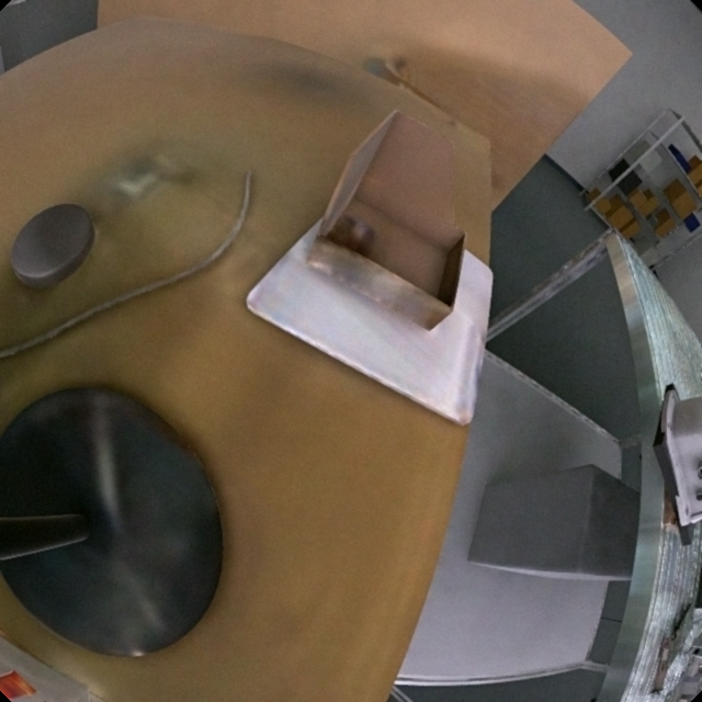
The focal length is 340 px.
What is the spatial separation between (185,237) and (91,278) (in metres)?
0.102

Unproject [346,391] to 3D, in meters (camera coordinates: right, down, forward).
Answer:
(-0.004, 0.034, 0.287)

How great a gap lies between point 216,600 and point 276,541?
6.7 cm

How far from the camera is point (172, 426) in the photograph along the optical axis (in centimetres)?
22.4

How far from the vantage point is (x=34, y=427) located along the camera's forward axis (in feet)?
0.542

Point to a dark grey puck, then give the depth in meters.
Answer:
(42,256), 0.206 meters

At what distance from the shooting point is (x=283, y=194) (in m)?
0.358

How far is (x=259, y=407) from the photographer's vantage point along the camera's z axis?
0.255 meters

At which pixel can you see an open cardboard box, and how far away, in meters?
(385, 233), 0.371 meters

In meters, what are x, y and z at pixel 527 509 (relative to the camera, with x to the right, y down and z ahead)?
(0.479, 0.431, 0.760)

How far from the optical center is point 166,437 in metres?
0.206

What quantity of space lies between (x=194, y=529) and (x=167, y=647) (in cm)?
10.7

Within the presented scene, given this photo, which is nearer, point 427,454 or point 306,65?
point 427,454

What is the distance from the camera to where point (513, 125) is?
0.649 m

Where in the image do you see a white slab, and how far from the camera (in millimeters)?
(362, 341), 303 millimeters

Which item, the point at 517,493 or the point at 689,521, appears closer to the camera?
the point at 689,521

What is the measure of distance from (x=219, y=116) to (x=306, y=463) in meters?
0.483

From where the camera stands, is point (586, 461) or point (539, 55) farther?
point (586, 461)

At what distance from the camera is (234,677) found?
0.156 metres

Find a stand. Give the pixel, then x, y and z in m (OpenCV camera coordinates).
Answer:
(104, 459), at (-0.168, 0.074, 0.179)

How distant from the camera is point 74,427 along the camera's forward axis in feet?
0.586
